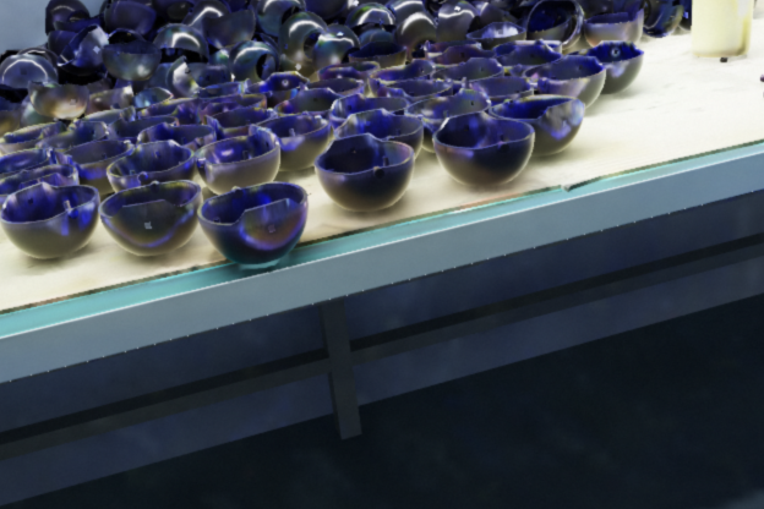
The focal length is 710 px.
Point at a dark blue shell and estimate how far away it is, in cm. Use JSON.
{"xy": [506, 140], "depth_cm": 50.7}
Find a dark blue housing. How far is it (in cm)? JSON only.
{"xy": [165, 215], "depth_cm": 43.5}
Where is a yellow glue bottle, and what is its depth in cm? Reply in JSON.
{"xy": [710, 27], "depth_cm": 68.2}
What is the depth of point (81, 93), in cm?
75.2
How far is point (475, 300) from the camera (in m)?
1.398
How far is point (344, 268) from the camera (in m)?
0.423
